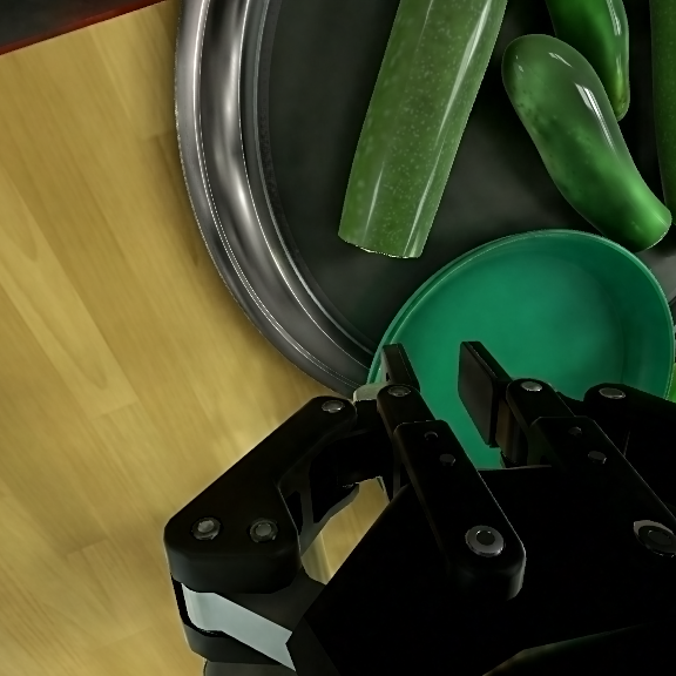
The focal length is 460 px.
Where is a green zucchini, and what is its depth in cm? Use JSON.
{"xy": [389, 187], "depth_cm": 18.8}
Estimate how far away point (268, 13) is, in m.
0.19
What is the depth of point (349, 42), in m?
0.20
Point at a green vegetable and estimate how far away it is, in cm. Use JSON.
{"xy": [561, 74], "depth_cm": 19.0}
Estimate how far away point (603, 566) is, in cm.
7.2
